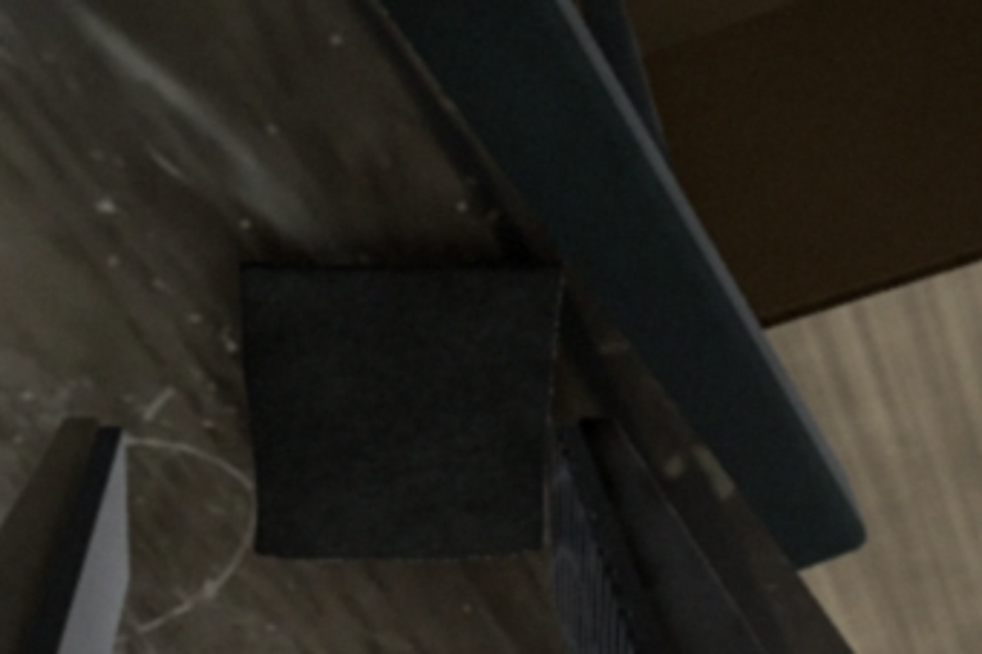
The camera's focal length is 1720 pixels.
the black square at column 355, row 381 span across	3.7 centimetres
